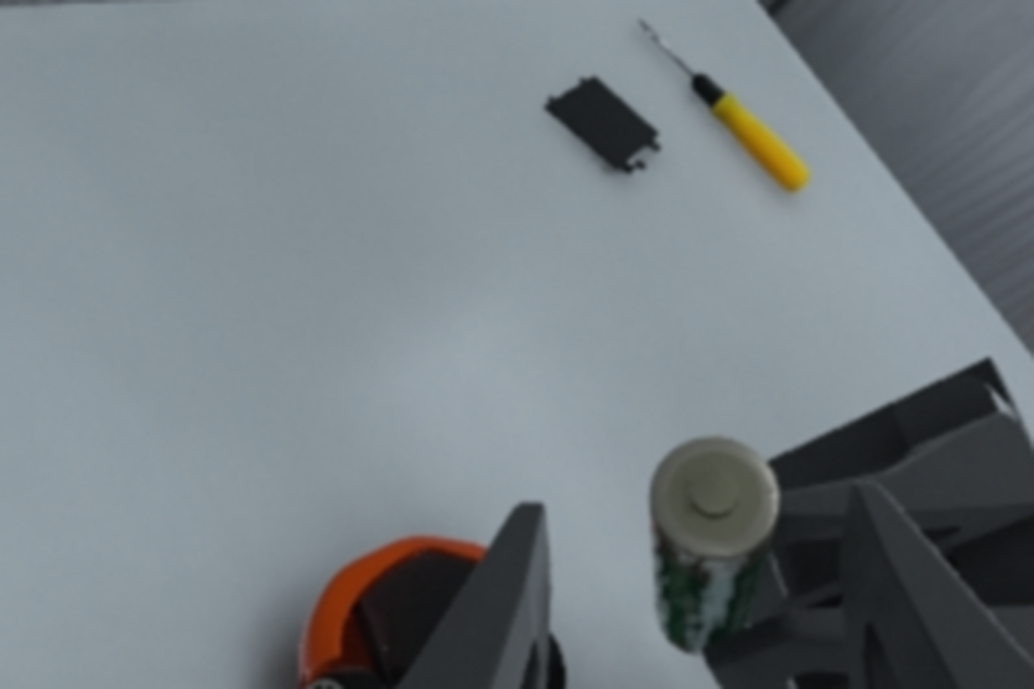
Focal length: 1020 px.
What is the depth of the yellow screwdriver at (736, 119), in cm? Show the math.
Physical size: about 13.7 cm
Opposite edges: (637, 21), (803, 186)
Size in pixels = sqrt((803 - 637)^2 + (186 - 21)^2) = 234 px
Distance = focal length * physical size / size in pixels = 1020 * 13.7 / 234 = 59.7 cm
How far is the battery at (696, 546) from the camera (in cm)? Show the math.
Physical size: about 1.3 cm
Opposite edges: (651, 546), (769, 546)
Size in pixels = 769 - 651 = 118 px
Distance = focal length * physical size / size in pixels = 1020 * 1.3 / 118 = 11.2 cm
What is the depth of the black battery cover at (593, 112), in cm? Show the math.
Physical size: about 4.7 cm
Opposite edges: (568, 91), (640, 152)
Size in pixels = sqrt((640 - 568)^2 + (152 - 91)^2) = 94 px
Distance = focal length * physical size / size in pixels = 1020 * 4.7 / 94 = 51.0 cm
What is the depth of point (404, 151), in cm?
41.4
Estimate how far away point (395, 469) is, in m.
0.329
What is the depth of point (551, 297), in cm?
42.5
